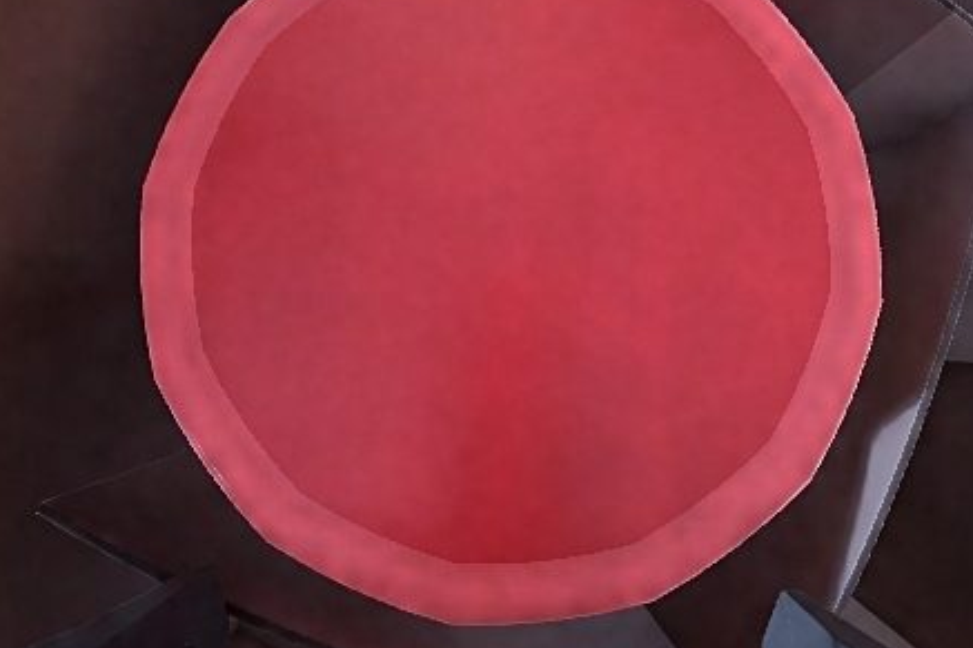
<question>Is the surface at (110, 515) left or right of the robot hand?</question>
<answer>left</answer>
